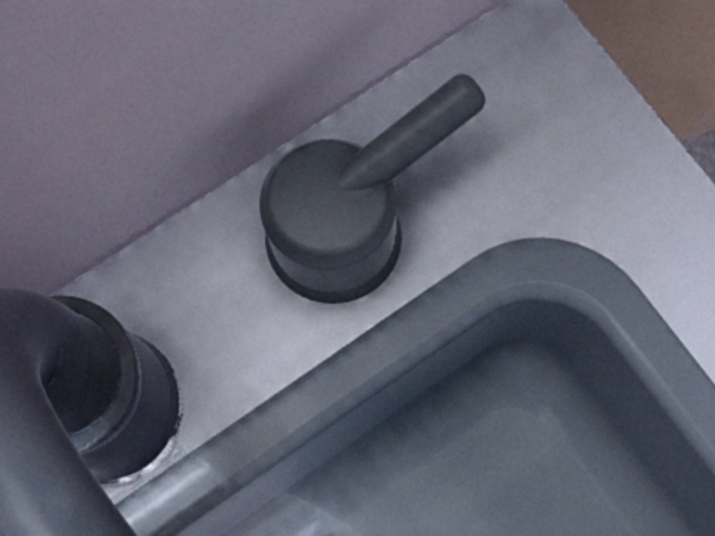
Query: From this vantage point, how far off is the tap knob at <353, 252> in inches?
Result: 11.0in.
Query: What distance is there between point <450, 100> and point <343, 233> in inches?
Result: 1.8in.
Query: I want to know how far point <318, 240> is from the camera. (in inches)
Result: 11.0in.
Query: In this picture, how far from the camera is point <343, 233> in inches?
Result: 11.0in.
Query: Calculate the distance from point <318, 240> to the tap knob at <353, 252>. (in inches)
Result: 0.4in.
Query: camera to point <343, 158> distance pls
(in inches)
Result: 11.2in.
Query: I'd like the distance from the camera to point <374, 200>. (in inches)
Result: 11.1in.
